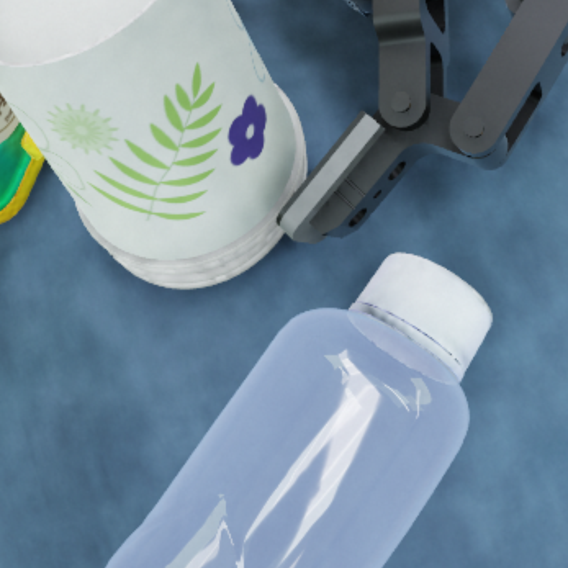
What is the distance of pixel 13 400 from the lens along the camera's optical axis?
0.191 m

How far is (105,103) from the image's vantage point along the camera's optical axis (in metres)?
0.113

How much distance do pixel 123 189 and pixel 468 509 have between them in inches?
4.95

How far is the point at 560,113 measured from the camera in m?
0.192

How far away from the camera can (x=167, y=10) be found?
0.105 meters

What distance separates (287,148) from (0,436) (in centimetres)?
13.2

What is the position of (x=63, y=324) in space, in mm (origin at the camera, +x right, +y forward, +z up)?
(-73, 196, -14)

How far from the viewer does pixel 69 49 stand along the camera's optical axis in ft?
0.350

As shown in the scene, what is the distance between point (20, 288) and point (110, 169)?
0.303ft

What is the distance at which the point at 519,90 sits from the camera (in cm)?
12.9

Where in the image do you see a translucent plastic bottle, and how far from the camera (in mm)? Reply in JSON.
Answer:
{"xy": [331, 501], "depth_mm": 118}

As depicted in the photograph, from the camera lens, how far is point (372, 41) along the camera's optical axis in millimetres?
212

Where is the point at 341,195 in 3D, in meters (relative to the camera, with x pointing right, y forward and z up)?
(0.015, 0.155, 0.022)

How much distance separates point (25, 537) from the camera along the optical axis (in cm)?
17.6

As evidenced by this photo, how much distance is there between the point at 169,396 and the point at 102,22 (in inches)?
4.48
